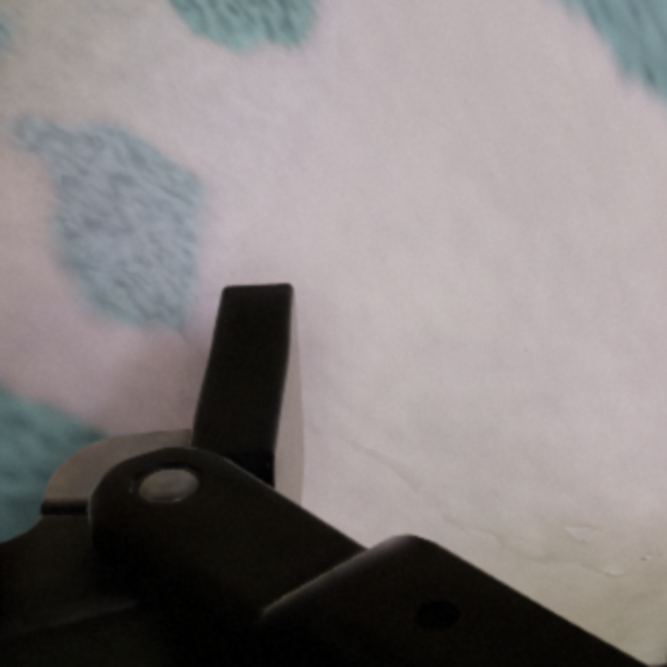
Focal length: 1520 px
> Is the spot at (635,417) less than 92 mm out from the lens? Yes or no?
no
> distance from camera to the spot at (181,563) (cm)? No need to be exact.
11 cm
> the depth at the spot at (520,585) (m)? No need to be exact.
0.19 m
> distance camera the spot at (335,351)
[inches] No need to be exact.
7 in
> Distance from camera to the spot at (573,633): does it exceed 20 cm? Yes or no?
no
